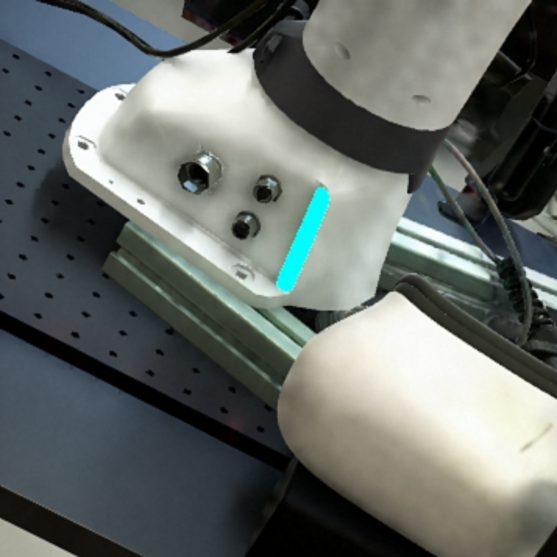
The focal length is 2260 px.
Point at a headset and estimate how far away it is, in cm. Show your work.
Pixel: (431, 450)
Opposite edges: (386, 524), (495, 332)
Size in the image = √((495 − 386)² + (524 − 332)²) = 221 px
Real size ≈ 12.7 cm
Distance = focal length × real size / size in the image = 2260 × 12.7 / 221 = 129.9 cm
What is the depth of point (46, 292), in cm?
138.0
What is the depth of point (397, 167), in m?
1.40
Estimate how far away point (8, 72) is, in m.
1.56
